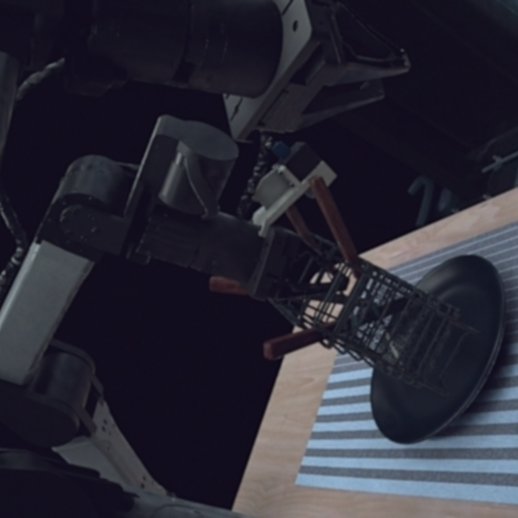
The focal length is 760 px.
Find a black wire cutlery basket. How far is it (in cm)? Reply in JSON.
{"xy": [386, 367], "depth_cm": 70.9}
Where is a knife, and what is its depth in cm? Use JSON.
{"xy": [316, 185], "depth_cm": 64.2}
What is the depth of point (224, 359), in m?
2.069
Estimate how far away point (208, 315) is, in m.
2.066
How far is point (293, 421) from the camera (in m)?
1.064
